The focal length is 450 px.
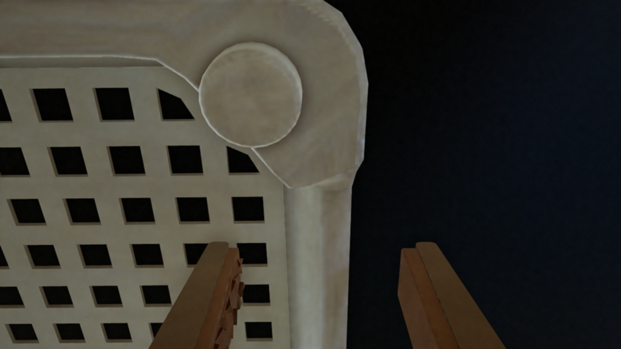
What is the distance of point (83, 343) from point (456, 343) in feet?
0.377

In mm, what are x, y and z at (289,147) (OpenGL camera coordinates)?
(-3, 4, -64)

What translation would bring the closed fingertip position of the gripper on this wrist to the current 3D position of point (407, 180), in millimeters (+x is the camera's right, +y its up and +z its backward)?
(21, 19, -14)

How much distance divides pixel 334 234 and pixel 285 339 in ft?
0.185

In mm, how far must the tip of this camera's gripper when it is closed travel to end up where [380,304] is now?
41

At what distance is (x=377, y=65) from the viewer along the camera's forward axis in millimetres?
98

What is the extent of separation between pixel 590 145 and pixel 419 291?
0.061m

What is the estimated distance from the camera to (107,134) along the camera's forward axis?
4.10 inches

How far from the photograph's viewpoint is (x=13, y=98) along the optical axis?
0.100 meters

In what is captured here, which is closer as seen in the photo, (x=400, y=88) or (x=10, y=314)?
(x=400, y=88)

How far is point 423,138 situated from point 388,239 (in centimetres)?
2.9

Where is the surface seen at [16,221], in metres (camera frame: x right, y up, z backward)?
(-0.076, -0.012, -0.116)

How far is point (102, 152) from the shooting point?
0.348ft

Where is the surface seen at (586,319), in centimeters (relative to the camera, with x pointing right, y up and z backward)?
(8.1, -4.3, -13.2)

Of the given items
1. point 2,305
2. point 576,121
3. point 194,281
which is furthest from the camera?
point 2,305

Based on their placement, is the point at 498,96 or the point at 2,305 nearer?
the point at 498,96

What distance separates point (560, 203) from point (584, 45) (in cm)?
4.0

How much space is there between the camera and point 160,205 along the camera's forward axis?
113 millimetres

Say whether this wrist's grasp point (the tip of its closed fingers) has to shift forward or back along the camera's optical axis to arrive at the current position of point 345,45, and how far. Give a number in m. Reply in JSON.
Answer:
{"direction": "back", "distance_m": 0.039}

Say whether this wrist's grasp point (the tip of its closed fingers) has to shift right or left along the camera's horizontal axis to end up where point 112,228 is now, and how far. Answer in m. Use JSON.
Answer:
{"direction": "left", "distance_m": 0.054}

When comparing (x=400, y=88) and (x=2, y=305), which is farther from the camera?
(x=2, y=305)

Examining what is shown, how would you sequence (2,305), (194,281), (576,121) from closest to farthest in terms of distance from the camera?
1. (194,281)
2. (576,121)
3. (2,305)

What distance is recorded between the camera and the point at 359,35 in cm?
9.5

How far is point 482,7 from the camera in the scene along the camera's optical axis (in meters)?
0.093

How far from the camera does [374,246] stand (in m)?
0.120

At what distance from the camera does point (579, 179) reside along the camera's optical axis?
0.364 ft

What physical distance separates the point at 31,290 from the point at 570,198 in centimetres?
14.6
